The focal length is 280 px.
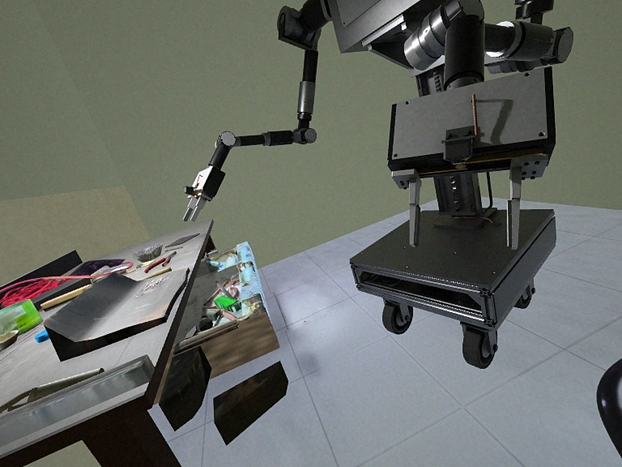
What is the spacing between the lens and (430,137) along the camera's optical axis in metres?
0.314

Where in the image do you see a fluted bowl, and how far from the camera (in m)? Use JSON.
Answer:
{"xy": [145, 254], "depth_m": 0.800}

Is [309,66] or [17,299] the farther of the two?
[309,66]

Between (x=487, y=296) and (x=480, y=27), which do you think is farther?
(x=487, y=296)

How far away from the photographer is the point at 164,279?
542 mm

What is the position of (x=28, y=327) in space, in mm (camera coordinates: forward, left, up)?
(545, 543, -182)

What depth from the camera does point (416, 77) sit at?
993 mm

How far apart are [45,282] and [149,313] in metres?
0.661

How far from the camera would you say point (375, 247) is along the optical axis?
1136 mm

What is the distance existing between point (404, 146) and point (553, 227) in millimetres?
986

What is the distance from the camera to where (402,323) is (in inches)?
45.12

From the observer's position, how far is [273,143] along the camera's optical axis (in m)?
1.064

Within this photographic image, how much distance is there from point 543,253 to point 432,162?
35.00 inches

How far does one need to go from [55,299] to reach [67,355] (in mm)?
373

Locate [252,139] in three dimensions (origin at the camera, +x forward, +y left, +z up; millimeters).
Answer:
(1022, 212, 340)

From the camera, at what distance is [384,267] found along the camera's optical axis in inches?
38.11

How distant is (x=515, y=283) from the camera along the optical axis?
31.36 inches

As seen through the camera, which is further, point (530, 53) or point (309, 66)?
point (309, 66)
